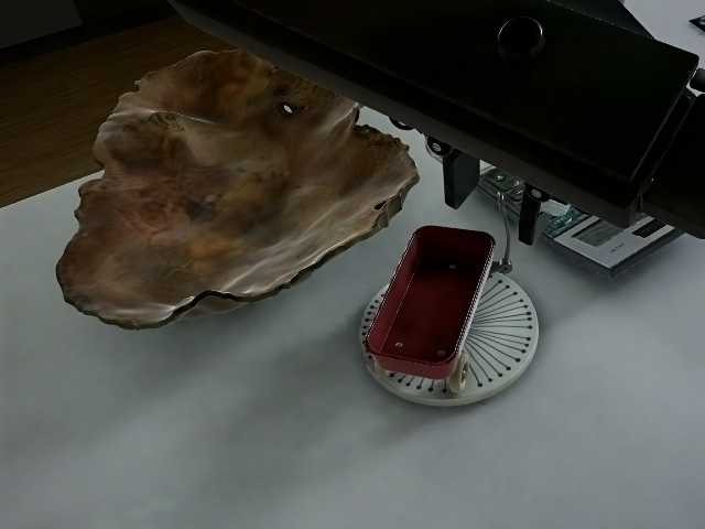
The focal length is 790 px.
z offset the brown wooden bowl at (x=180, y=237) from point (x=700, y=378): 12.9 cm
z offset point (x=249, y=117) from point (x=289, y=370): 16.4 cm
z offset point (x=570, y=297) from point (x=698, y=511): 10.5 cm
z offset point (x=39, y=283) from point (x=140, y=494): 14.0 cm
